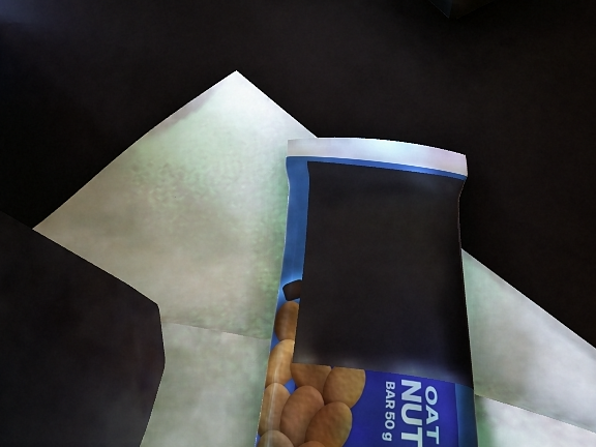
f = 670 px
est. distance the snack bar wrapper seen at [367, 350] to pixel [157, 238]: 70 mm
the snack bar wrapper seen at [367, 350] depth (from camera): 144 mm
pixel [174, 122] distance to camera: 205 mm
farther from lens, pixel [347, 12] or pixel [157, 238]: pixel [347, 12]
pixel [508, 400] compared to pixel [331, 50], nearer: pixel [508, 400]
